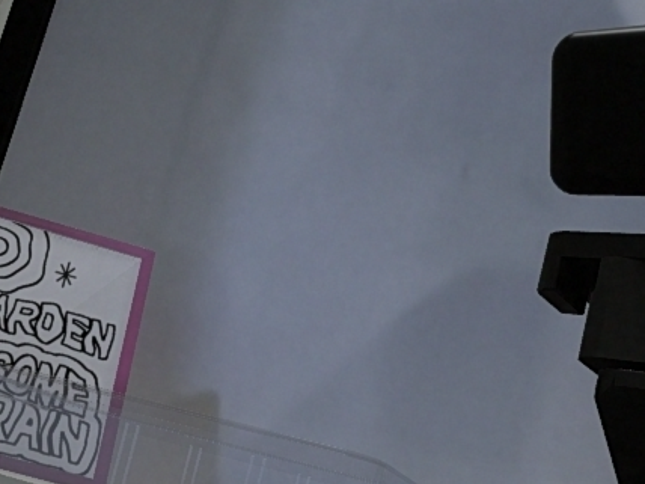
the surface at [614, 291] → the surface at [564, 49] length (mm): 78
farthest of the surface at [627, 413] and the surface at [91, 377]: surface at [91, 377]
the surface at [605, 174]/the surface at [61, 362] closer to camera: surface at [605, 174]
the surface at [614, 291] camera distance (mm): 208
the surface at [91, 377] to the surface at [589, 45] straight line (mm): 542
